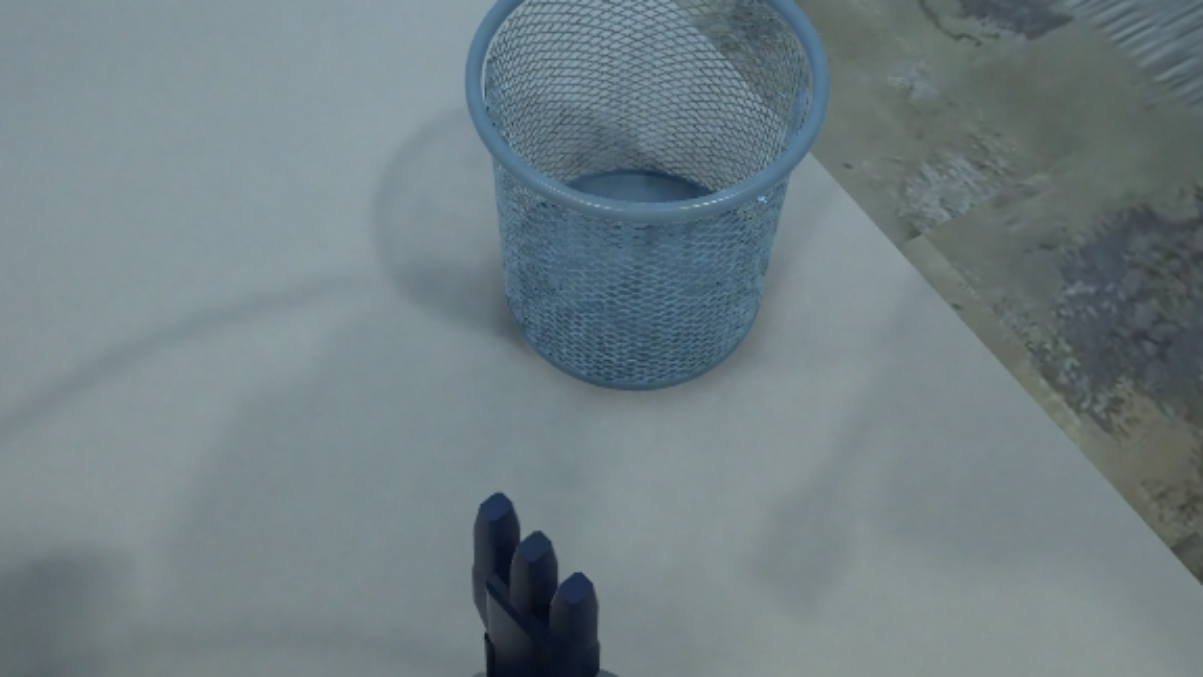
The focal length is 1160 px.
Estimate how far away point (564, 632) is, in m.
0.07
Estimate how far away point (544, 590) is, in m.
0.07
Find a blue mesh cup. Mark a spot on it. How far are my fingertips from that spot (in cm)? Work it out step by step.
Where the fingertips would meet: pixel (537, 654), depth ≈ 9.7 cm
Blue mesh cup: pixel (675, 218), depth ≈ 26.2 cm
Forward = object depth - fingertip depth = 26.2 - 9.7 = 16.5 cm
Right of the fingertips ≈ 3.2 cm
Down from the fingertips ≈ -4.3 cm
Straight-line distance = √(forward² + right² + down²) = √(16.5² + 3.2² + (-4.3)²) = 17.3 cm
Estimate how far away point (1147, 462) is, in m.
1.44
